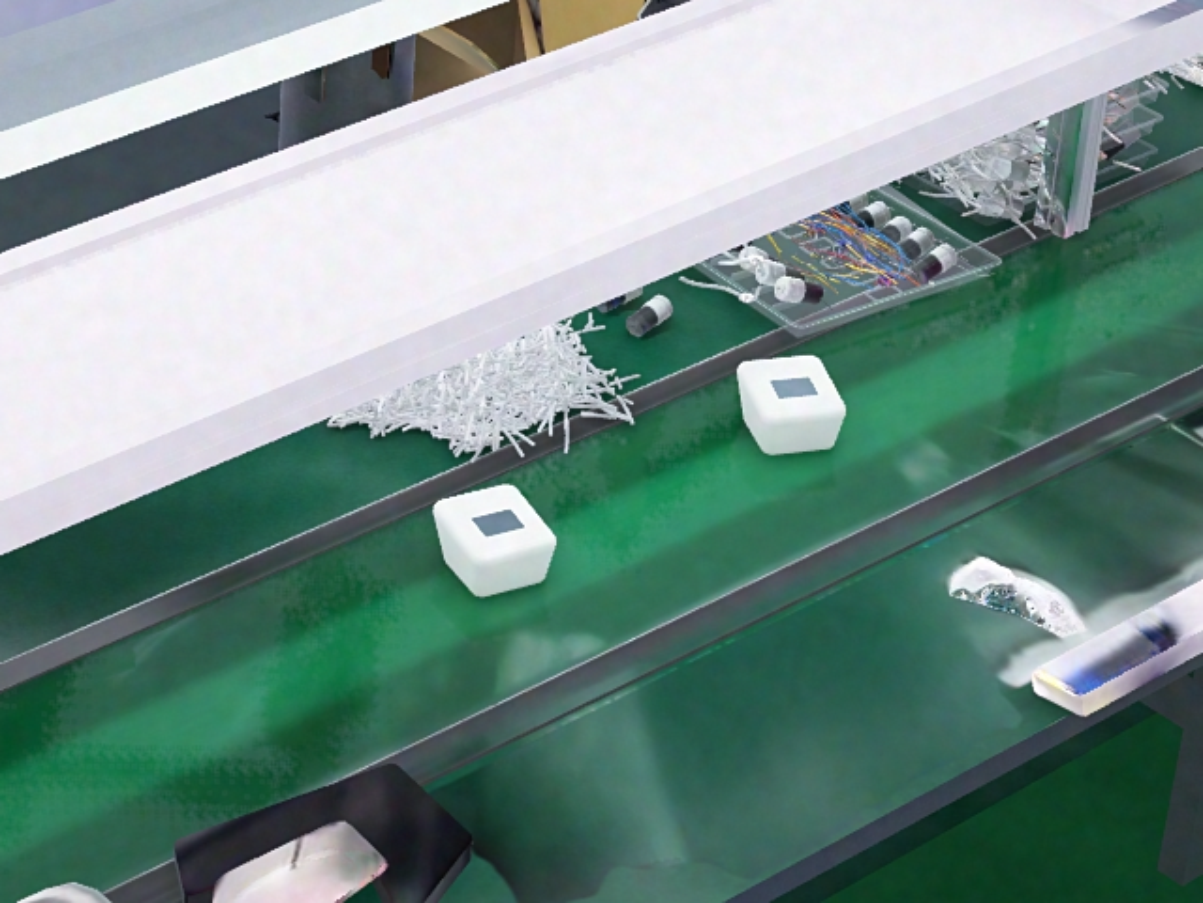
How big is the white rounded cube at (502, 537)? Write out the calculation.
Physical size ≈ 10.7 cm
Opposite edges: (443, 553), (546, 527)
Apparent size = √((546 - 443)² + (553 - 527)²) = 106 px
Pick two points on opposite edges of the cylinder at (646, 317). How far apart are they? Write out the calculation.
Physical size ≈ 5.7 cm
Opposite edges: (629, 331), (669, 301)
Apparent size = √((669 - 629)² + (331 - 301)²) = 50 px
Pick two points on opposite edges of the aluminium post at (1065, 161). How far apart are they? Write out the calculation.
Physical size ≈ 6.3 cm
Opposite edges: (1043, 158), (1097, 166)
Apparent size = √((1097 - 1043)² + (166 - 158)²) = 55 px
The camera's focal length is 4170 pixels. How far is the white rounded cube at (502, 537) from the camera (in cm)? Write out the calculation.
Depth = focal length × physical size / apparent size = 4170 × 10.7 / 106 = 420.9 cm
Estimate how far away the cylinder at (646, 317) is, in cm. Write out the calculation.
Depth = focal length × physical size / apparent size = 4170 × 5.7 / 50 = 475.4 cm
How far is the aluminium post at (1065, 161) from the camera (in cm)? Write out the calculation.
Depth = focal length × physical size / apparent size = 4170 × 6.3 / 55 = 477.7 cm
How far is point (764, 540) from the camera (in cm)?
426.9
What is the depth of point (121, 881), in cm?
373.3
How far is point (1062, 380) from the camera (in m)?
4.58
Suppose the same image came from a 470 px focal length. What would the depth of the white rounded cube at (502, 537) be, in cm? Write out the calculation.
Depth = focal length × physical size / apparent size = 470 × 10.7 / 106 = 47.4 cm
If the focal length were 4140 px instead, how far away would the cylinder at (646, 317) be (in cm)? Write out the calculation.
Depth = focal length × physical size / apparent size = 4140 × 5.7 / 50 = 472.0 cm
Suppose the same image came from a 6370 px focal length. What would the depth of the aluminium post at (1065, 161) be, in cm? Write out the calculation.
Depth = focal length × physical size / apparent size = 6370 × 6.3 / 55 = 729.7 cm
